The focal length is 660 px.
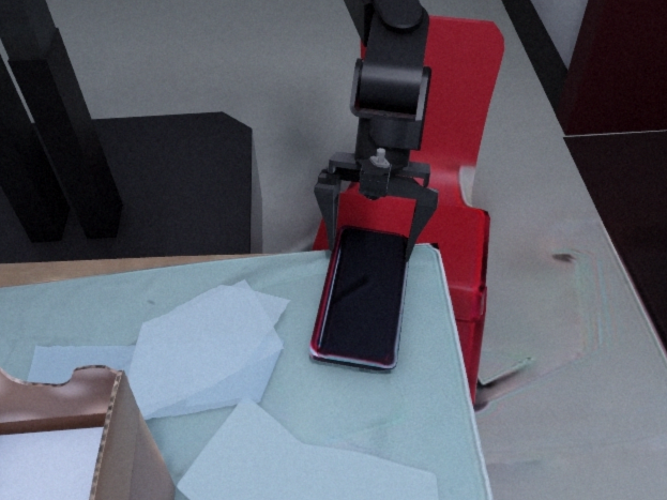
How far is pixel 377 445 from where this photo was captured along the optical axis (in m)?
0.589

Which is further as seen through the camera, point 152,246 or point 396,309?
point 152,246

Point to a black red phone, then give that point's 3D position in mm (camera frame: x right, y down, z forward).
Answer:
(351, 293), at (19, 45, 672)

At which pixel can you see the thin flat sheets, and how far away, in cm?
(230,336), 61.6 cm

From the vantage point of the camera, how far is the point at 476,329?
1.055 metres

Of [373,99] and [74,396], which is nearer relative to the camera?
[74,396]

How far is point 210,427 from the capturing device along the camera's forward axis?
1.965 ft

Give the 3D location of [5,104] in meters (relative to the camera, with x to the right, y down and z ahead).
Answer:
(-0.476, -0.212, 0.959)

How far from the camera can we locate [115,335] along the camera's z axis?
66.5 centimetres

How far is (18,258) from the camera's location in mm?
1110

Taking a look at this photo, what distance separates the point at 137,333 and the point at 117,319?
0.031 meters

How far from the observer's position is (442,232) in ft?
3.554

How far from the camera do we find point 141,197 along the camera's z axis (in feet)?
3.944

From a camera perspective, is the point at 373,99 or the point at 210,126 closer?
the point at 373,99

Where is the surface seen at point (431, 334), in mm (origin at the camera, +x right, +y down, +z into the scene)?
(101, 86, 670)

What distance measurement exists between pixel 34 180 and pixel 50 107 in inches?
6.30

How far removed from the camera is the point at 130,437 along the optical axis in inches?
16.93

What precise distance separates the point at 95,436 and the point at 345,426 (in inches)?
9.05
